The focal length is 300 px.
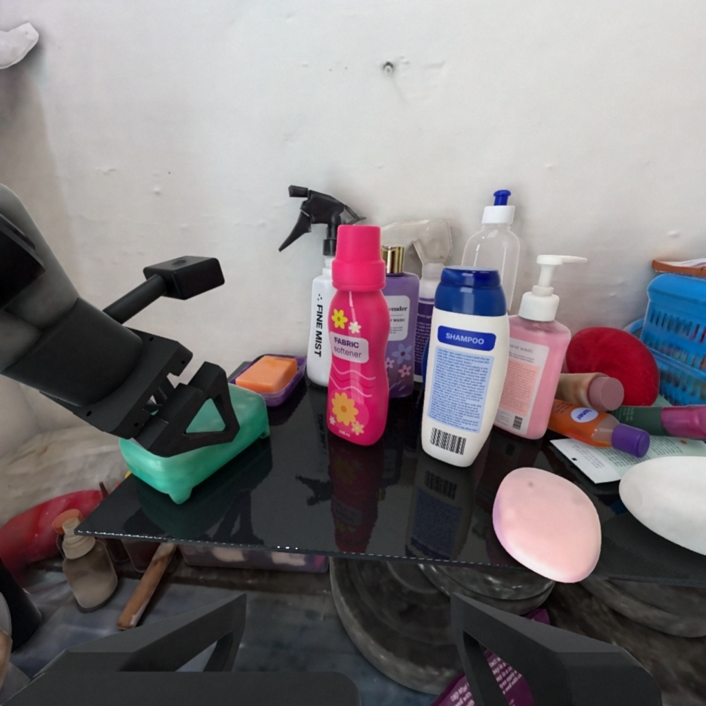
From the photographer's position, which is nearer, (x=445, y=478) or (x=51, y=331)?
(x=51, y=331)

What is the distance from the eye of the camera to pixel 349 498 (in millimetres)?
251

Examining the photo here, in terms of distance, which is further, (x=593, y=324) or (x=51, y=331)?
(x=593, y=324)

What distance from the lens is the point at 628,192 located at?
1.205 ft

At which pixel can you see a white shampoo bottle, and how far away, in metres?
(472, 391), 0.249 metres

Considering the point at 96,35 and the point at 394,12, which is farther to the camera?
the point at 96,35

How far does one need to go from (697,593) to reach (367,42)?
701mm

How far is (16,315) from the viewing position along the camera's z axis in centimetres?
15.4

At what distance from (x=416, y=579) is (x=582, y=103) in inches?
23.90

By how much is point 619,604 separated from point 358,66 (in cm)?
70.6

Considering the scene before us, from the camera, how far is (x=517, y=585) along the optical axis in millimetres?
342

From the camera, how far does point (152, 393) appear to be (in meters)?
0.187

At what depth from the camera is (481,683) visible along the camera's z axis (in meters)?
0.106

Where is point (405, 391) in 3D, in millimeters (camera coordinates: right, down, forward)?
(68, 50, 393)

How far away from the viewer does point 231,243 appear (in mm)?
425

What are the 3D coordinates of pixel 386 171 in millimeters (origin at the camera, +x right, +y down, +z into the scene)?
(41, -225, 378)

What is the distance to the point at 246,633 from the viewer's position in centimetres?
39.6

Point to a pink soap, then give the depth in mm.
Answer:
[560, 539], 193 mm

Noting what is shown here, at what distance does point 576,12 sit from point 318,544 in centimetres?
55.3
